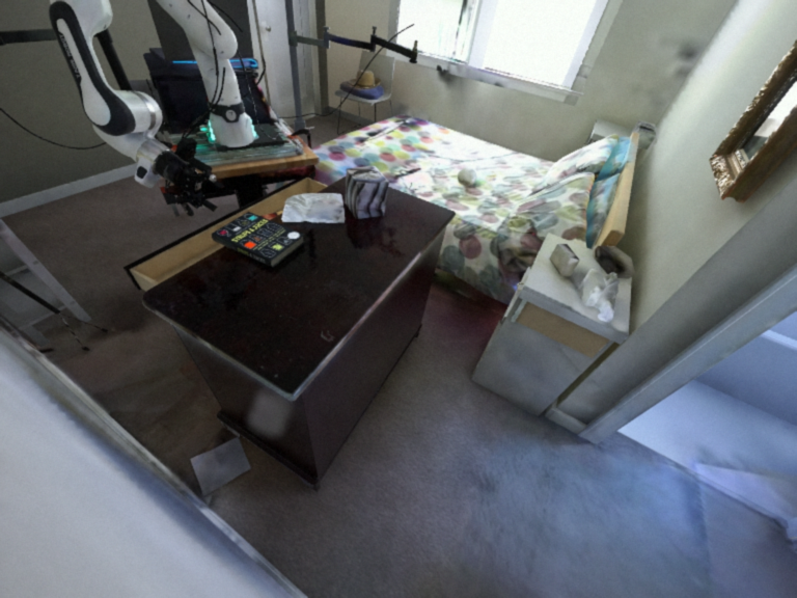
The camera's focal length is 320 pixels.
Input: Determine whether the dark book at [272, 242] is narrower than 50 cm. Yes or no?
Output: Yes
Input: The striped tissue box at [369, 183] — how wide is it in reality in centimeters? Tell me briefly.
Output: Something like 15.4 cm.
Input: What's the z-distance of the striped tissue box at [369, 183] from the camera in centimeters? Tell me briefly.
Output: 105.1 cm, roughly.
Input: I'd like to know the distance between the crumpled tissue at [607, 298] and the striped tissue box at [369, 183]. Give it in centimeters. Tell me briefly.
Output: My estimate is 90.2 cm.
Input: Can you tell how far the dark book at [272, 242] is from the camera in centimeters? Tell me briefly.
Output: Roughly 94.0 cm from the viewpoint.
